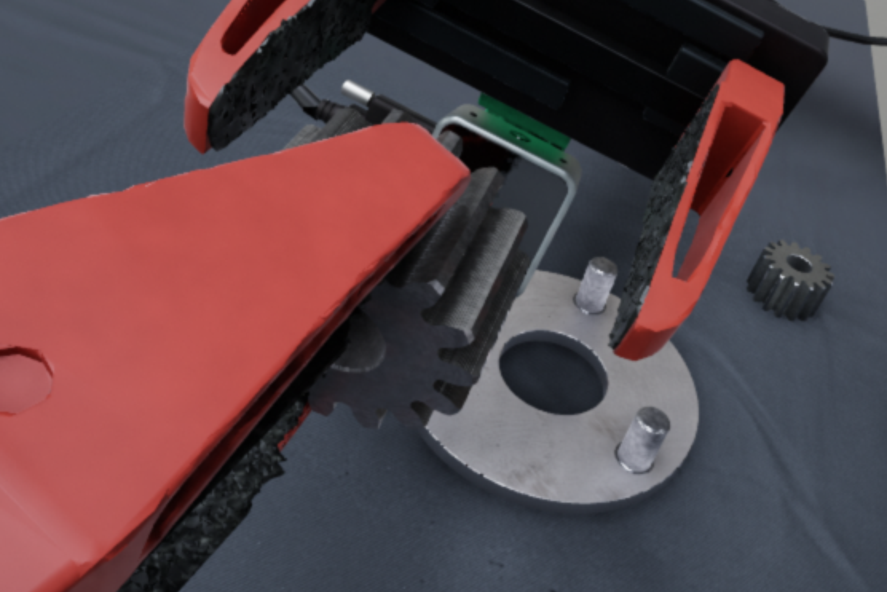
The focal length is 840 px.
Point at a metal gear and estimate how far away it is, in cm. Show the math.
Location: (777, 272)
Edges: (756, 262), (823, 300)
Apparent size = √((823 − 756)² + (300 − 262)²) = 77 px
Real size ≈ 4.2 cm
Distance from the camera = focal length × real size ÷ apparent size = 840 × 4.2 ÷ 77 = 45.8 cm
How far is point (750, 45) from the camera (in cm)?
17.8
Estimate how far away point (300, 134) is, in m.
0.12
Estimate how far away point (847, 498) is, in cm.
37.4
